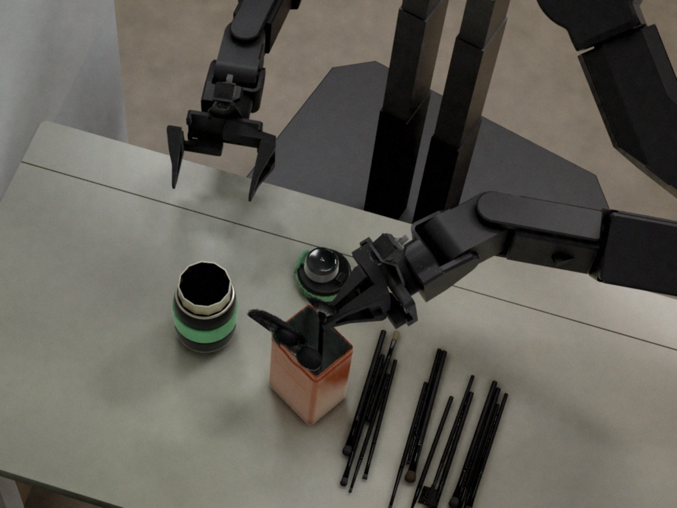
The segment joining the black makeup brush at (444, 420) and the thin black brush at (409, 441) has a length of 0.2 ft.
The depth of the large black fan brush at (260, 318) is 5.4 ft.
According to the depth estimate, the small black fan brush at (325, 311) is 5.2 ft from the camera.
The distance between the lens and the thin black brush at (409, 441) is 5.8 ft.
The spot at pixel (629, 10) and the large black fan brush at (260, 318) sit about 1.8 ft from each other.
